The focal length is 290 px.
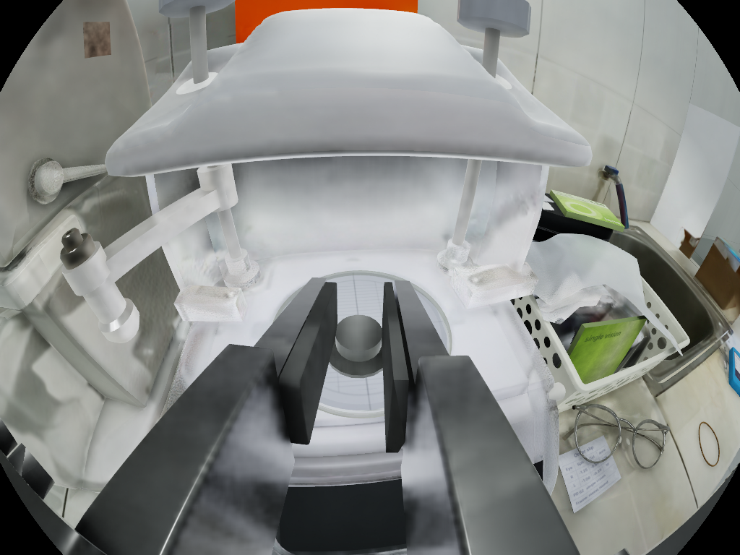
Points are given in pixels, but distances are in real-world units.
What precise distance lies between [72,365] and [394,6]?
1.507 feet

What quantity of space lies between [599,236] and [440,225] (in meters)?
0.250

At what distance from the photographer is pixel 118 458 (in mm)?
126

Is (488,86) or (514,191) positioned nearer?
(488,86)

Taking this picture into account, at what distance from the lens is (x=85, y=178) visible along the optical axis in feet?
0.361

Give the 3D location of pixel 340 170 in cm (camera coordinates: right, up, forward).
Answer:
(-1.4, 5.0, 12.7)

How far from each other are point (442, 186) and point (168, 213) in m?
0.123

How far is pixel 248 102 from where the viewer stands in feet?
0.132

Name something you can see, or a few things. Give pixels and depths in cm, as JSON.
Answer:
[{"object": "white tissue paper", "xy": [580, 272], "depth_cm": 20.6}, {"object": "white prescription slip", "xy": [603, 476], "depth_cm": 14.3}]

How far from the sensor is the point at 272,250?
14.8 centimetres

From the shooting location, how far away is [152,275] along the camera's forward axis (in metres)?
0.195

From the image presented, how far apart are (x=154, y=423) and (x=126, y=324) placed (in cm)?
16.5

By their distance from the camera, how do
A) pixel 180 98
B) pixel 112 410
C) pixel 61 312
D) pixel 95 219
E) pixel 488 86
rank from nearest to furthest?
pixel 488 86 < pixel 180 98 < pixel 61 312 < pixel 95 219 < pixel 112 410

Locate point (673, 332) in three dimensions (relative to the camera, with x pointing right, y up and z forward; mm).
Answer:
(330, -59, 179)

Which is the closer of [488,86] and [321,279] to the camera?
[488,86]

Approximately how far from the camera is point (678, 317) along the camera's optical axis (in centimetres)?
37.5

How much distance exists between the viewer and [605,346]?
7.15 inches

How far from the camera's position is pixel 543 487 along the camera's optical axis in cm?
1.5
